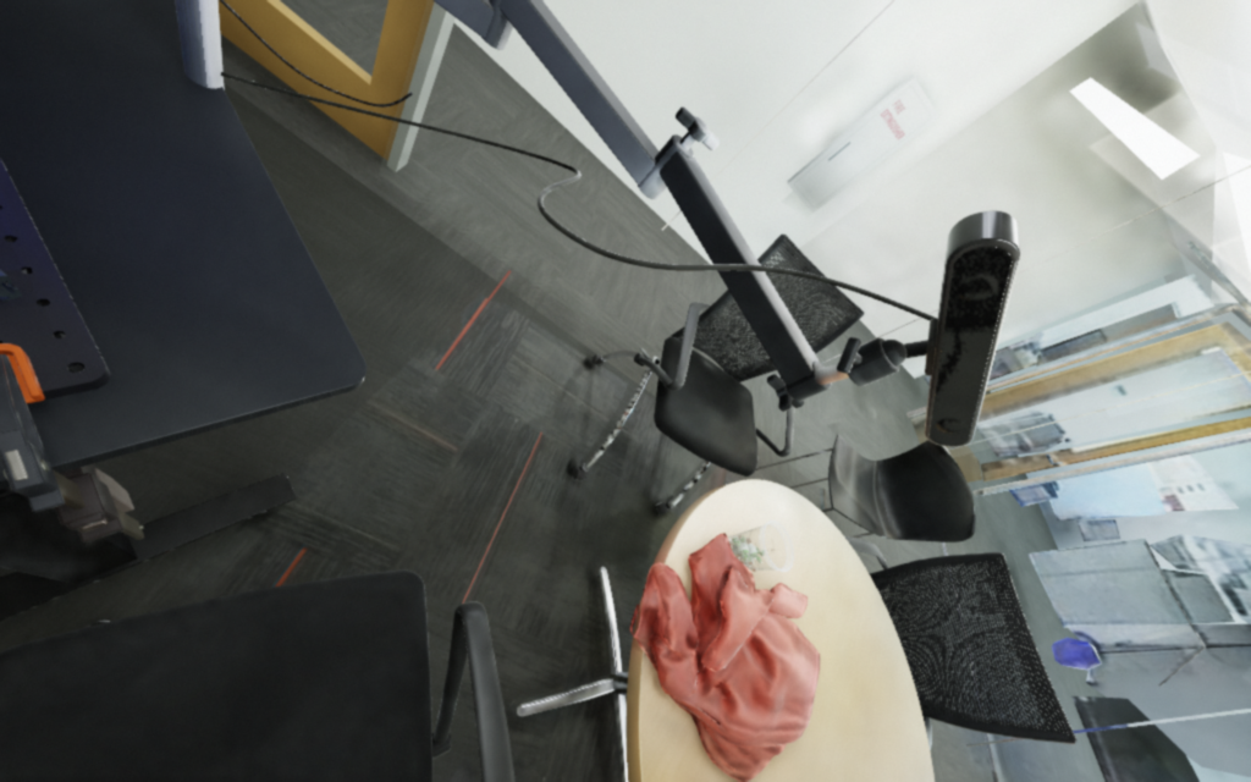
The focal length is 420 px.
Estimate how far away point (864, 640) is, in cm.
104.8
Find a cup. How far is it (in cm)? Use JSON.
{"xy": [777, 549], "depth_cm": 84.2}
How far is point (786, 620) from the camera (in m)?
0.798
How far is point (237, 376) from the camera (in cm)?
34.4
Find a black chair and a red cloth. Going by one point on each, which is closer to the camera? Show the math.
Black chair: pixel (1003, 585), depth ≈ 129.1 cm
Red cloth: pixel (761, 706), depth ≈ 68.4 cm
Depths: 68.4 < 129.1
Closer: red cloth
